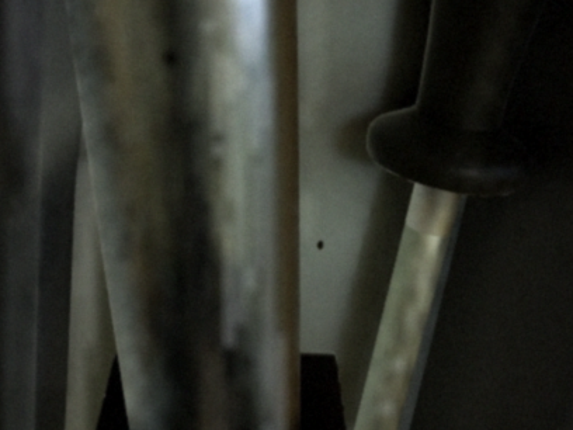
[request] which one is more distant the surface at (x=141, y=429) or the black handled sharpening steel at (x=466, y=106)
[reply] black handled sharpening steel at (x=466, y=106)
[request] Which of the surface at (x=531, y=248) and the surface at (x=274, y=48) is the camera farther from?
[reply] surface at (x=531, y=248)
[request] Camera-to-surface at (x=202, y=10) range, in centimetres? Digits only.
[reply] 8.0
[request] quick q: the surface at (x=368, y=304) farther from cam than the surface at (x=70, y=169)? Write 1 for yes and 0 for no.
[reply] 1
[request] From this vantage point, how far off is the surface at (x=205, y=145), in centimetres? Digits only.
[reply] 8.5
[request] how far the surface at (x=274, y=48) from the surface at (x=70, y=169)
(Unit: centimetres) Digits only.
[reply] 10.5
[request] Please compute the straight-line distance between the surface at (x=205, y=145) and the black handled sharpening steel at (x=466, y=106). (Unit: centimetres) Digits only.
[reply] 9.7
